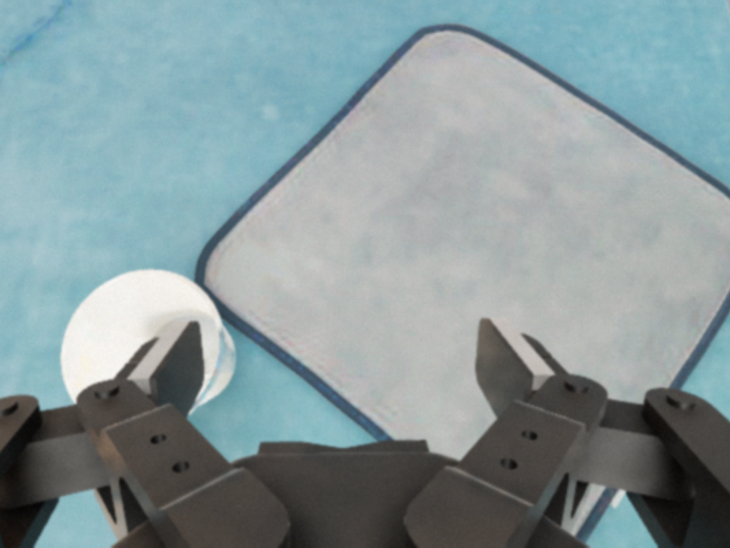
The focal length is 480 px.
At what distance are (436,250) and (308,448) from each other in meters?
0.263

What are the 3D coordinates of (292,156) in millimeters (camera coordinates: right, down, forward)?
(-54, -86, 349)

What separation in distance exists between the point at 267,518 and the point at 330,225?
28.7cm

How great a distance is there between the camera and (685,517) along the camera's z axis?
0.321ft

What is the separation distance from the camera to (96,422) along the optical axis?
3.53 inches

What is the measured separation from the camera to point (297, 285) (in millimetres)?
327

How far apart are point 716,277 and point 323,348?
275mm

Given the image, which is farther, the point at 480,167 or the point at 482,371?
the point at 480,167

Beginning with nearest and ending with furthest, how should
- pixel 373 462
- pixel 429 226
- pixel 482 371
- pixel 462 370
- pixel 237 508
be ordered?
1. pixel 237 508
2. pixel 373 462
3. pixel 482 371
4. pixel 462 370
5. pixel 429 226

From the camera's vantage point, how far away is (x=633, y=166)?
0.364 m

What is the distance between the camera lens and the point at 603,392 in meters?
0.104

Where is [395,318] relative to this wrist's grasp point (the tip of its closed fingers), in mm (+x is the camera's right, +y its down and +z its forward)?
(28, 9, 171)

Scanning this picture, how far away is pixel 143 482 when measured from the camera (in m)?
0.068

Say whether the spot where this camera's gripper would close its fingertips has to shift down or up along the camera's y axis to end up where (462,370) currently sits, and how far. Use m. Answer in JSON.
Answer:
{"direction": "down", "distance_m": 0.042}

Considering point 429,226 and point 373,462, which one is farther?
point 429,226

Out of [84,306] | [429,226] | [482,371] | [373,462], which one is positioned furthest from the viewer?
[429,226]

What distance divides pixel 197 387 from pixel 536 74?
1.154ft

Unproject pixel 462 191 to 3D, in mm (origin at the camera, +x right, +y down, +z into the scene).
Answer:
(69, -60, 351)

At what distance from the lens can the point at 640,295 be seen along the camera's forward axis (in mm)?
340

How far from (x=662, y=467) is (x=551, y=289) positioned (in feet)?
0.815

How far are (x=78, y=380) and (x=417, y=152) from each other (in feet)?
0.857

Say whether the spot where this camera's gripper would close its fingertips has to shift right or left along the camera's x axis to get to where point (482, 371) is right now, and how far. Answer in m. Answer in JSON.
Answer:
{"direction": "right", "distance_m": 0.043}

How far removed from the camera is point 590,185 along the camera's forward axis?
1.174 ft

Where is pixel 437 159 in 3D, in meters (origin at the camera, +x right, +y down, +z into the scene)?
(0.053, -0.084, 0.356)

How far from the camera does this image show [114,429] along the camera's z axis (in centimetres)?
8.0

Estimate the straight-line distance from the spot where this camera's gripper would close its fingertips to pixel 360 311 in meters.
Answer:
0.171

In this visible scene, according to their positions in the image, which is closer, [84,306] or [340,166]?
[84,306]
